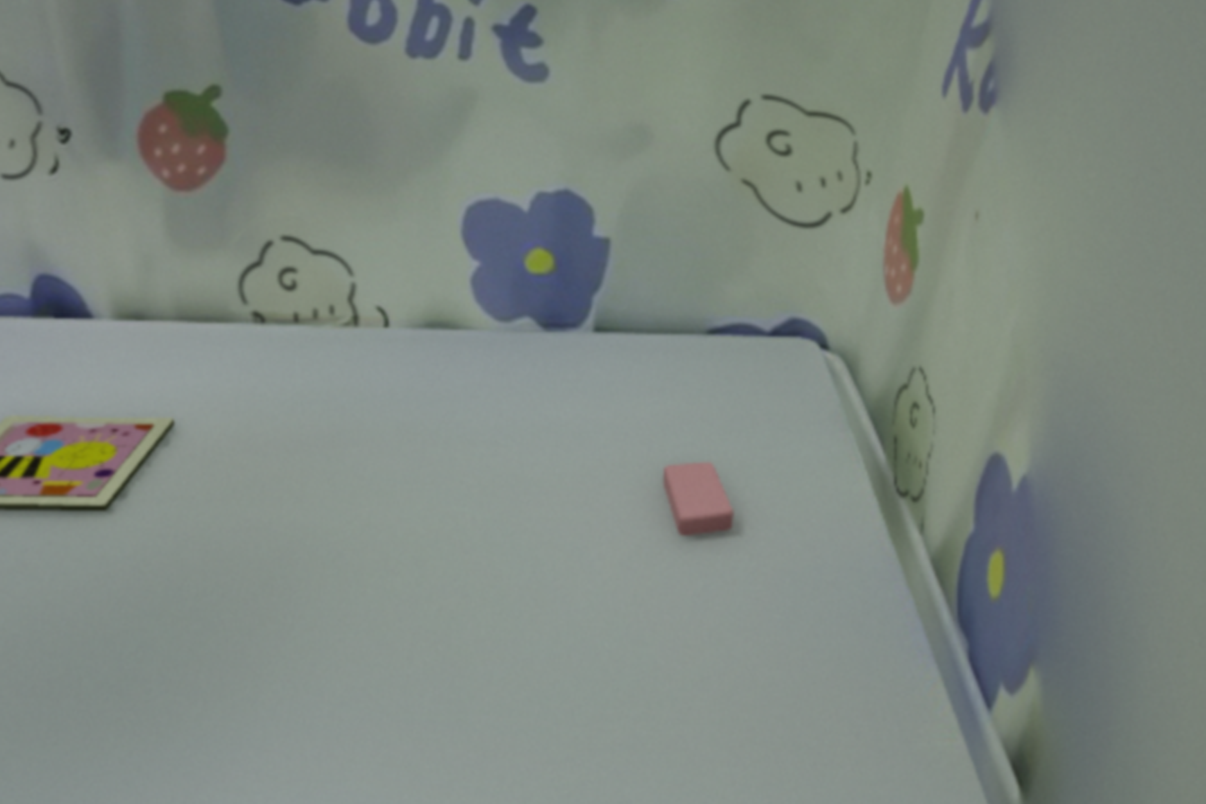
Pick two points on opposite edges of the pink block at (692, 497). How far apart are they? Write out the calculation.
Physical size ≈ 3.3 cm
Edge pixels: (668, 501), (725, 494)
Apparent size = √((725 − 668)² + (501 − 494)²) = 57 px
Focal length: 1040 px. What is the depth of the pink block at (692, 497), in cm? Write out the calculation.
Distance from the camera = focal length × physical size / apparent size = 1040 × 3.3 / 57 = 60.2 cm
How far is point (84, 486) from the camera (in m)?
0.600
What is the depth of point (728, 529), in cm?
58.1
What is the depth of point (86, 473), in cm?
61.3
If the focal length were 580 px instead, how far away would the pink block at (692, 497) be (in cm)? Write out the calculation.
Distance from the camera = focal length × physical size / apparent size = 580 × 3.3 / 57 = 33.6 cm
